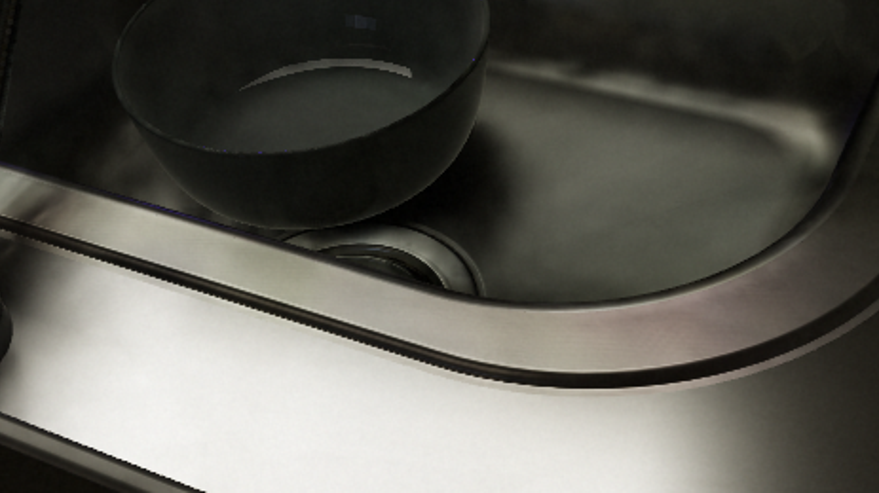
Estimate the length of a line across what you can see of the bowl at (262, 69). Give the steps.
Real size ≈ 17.0 cm
Edge pixels: (113, 88), (484, 88)
Size in pixels = 484 - 113 = 371 px
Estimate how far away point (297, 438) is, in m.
0.322
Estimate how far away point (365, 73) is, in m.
0.692
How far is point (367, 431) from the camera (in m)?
0.322
